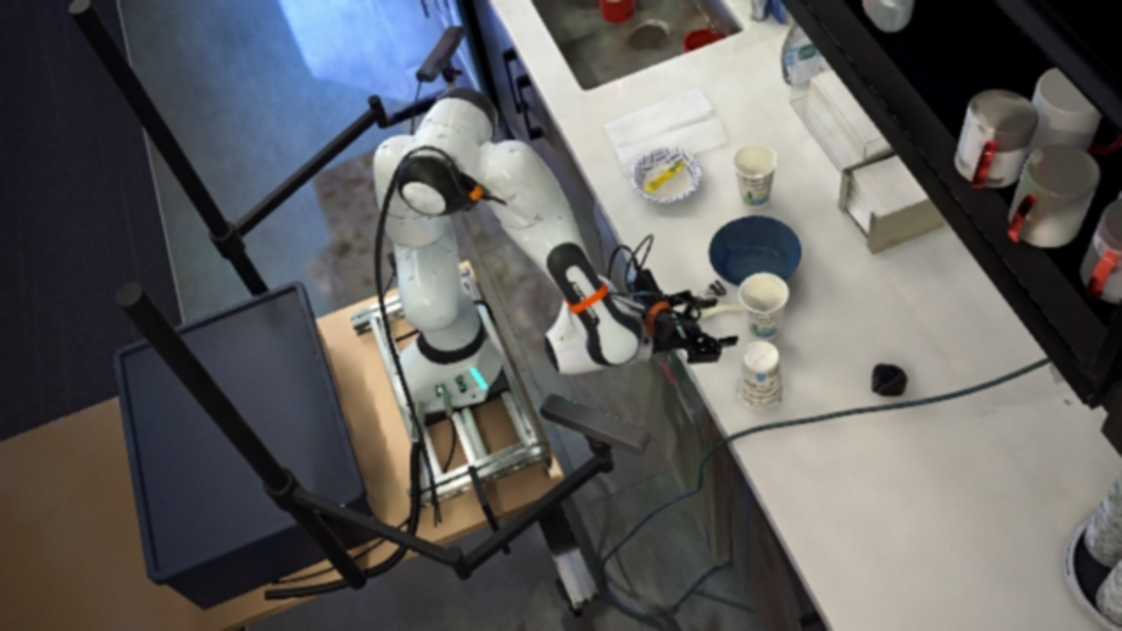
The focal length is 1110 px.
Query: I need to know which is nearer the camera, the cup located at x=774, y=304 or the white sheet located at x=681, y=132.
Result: The cup.
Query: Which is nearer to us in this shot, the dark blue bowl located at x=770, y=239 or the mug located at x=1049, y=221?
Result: The mug.
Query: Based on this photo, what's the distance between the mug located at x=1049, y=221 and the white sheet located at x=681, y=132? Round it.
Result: 1.2 metres.
